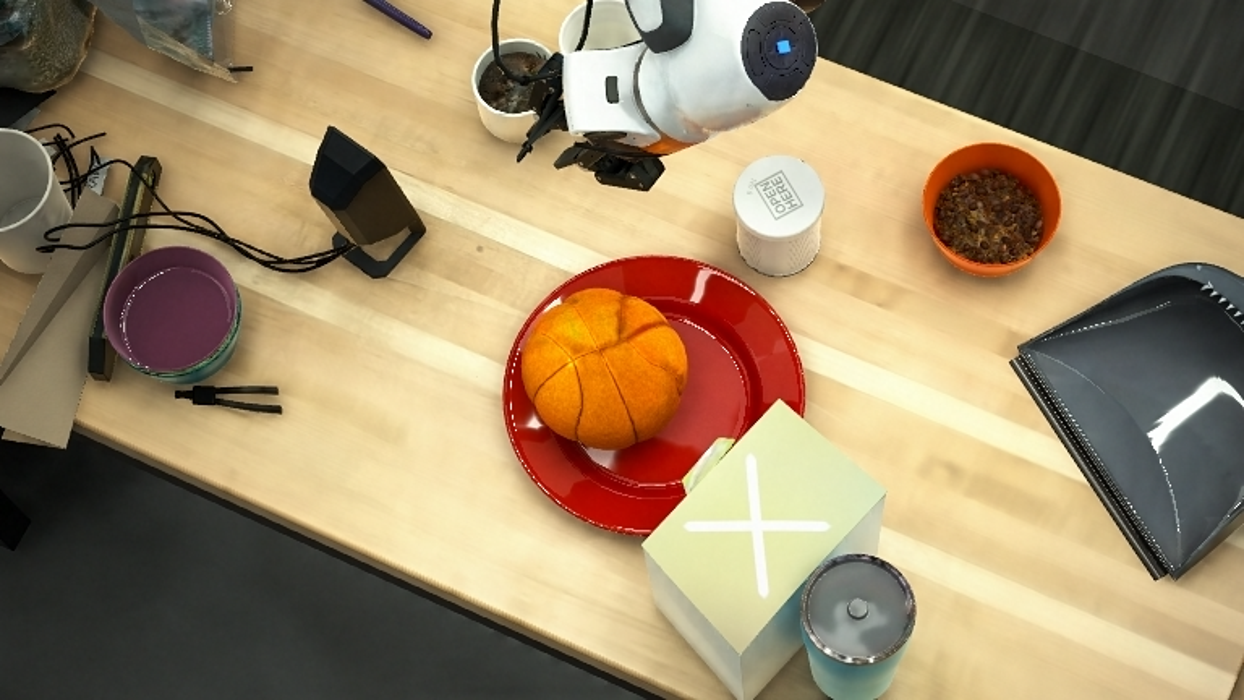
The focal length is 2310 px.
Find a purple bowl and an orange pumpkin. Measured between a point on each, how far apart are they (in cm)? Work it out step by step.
Purple bowl: at (172, 298), depth: about 204.2 cm
Orange pumpkin: at (613, 396), depth: about 191.1 cm
Offset across the image: about 39.9 cm
Depth offset = 204.2 - 191.1 = 13.1 cm
Total distance = sqrt(offset across the image^2 + depth offset^2) = sqrt(39.9^2 + 13.1^2) = 42.0 cm
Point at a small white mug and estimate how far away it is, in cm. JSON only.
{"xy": [509, 132], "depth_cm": 209.7}
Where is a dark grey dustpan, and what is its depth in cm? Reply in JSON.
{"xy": [1181, 404], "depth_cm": 197.4}
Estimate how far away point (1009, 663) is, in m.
1.91
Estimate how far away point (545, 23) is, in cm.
216.4
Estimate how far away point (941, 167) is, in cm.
203.5
